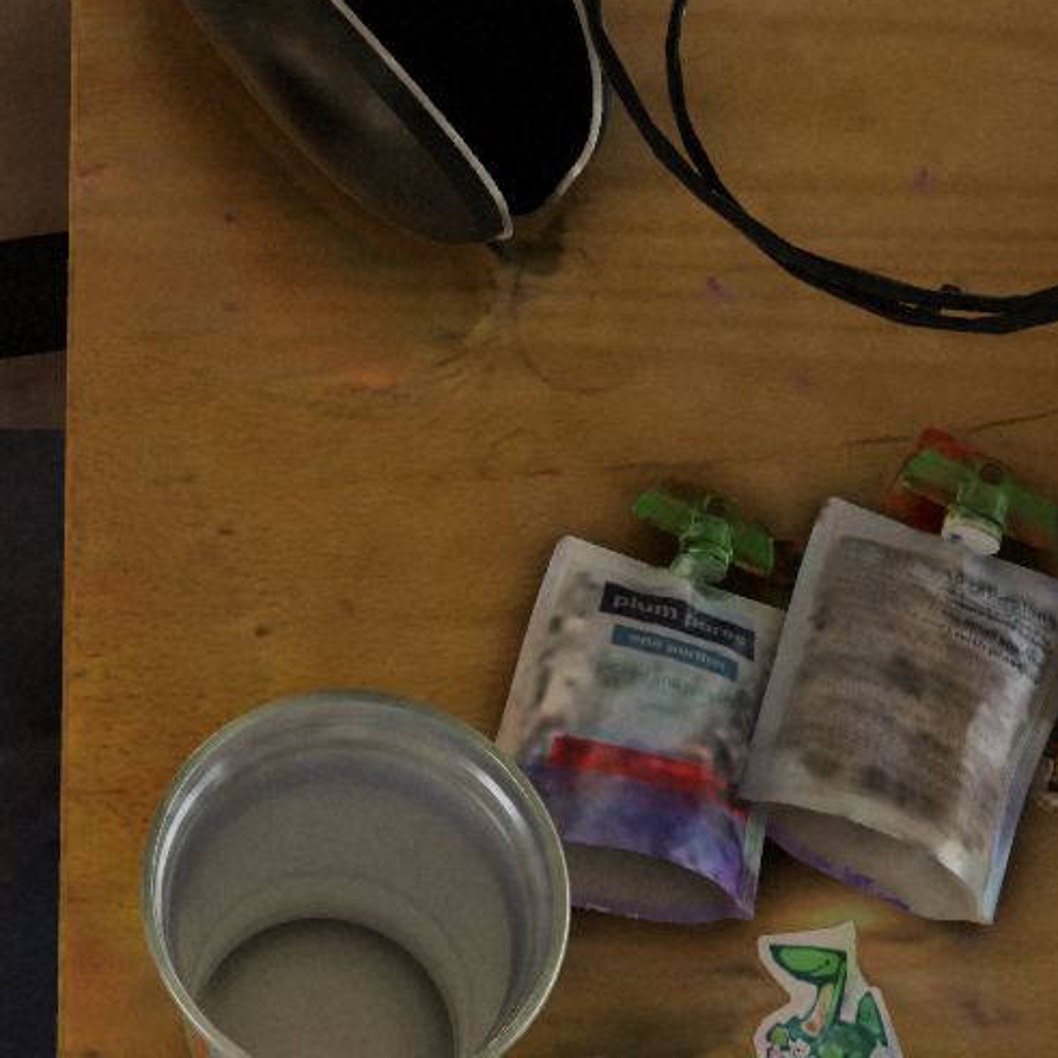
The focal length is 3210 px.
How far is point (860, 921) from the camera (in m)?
0.856
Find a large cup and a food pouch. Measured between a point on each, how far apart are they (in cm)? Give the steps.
Large cup: at (326, 822), depth: about 80.6 cm
Food pouch: at (949, 666), depth: about 87.0 cm
Gap in the image plane: about 17.7 cm
Depth gap = 87.0 - 80.6 = 6.4 cm
Straight-line distance = sqrt(gap in the image plane^2 + depth gap^2) = sqrt(17.7^2 + 6.4^2) = 18.8 cm
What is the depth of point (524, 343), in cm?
94.7
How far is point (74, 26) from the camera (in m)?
1.007
